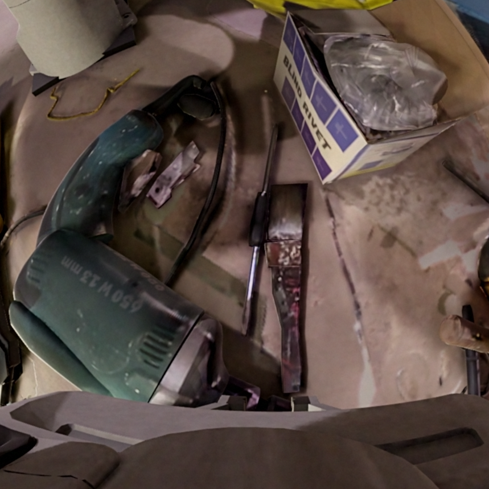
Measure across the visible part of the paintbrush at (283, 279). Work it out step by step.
Real size ≈ 18.9 cm
Endpoints: (281, 373), (287, 183)
Size in the image = √((287 - 281)² + (373 - 183)²) = 190 px
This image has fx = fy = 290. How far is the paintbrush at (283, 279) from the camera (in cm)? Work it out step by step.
Depth = focal length × real size / size in the image = 290 × 18.9 / 190 = 28.8 cm
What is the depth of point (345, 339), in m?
0.28
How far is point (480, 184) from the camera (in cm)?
32.1
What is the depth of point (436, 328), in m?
0.29
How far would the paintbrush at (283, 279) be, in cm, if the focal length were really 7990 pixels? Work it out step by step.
Depth = focal length × real size / size in the image = 7990 × 18.9 / 190 = 794.8 cm
